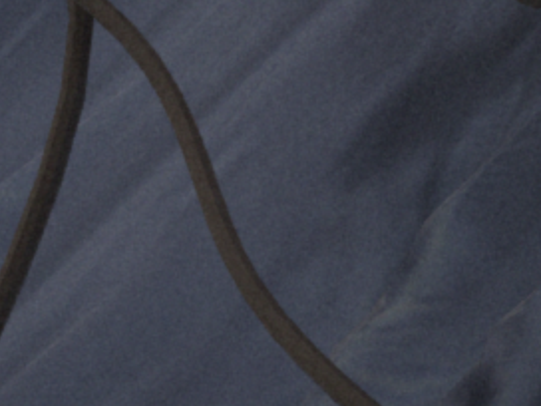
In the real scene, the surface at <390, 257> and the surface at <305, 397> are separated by 26 millimeters, point to point.
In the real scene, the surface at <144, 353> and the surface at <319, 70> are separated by 68 millimeters, point to point.
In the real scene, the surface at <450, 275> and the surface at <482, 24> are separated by 66 millimeters, point to point.
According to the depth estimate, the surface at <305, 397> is 546 millimeters from the camera.
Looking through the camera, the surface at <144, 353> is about 594 millimeters away.
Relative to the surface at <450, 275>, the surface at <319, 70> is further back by 107 millimeters.
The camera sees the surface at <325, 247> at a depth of 569 millimeters.
